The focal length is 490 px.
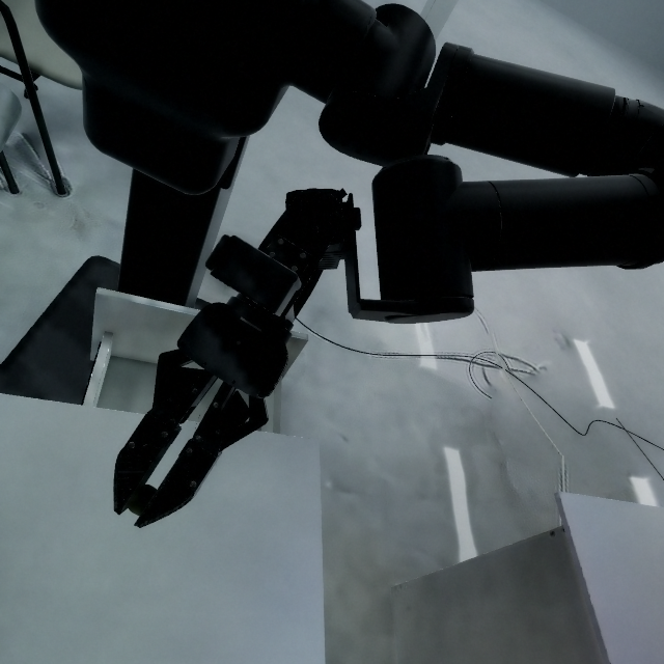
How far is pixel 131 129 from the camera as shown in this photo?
578mm

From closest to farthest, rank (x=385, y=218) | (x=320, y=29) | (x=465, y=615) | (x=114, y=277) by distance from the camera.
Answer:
(x=385, y=218)
(x=320, y=29)
(x=465, y=615)
(x=114, y=277)

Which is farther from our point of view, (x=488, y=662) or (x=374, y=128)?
(x=488, y=662)

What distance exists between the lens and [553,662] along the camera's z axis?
3.107 feet

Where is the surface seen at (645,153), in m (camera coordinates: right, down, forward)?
(0.258, -0.147, 0.398)

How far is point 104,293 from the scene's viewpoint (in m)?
0.83

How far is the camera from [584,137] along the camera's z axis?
1.463ft

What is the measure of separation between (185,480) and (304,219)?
0.680 ft

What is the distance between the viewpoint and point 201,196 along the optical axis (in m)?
0.83

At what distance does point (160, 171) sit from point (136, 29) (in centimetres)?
18.0

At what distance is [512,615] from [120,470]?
3.403ft

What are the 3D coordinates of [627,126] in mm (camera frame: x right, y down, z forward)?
(267, -187, 440)

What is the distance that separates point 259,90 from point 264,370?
1.016ft

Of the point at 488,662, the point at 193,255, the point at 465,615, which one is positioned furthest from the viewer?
the point at 465,615

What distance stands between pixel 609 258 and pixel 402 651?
1.39 meters

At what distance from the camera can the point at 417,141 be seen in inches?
18.29

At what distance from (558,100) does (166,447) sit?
45.4 centimetres

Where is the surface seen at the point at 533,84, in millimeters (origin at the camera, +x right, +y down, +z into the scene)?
(187, -229, 449)

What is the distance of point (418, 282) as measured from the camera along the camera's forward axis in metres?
0.36

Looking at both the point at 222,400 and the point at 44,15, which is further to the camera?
the point at 44,15

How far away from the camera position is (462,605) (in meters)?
1.21

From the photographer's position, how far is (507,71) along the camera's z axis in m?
0.46

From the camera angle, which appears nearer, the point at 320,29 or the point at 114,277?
the point at 320,29
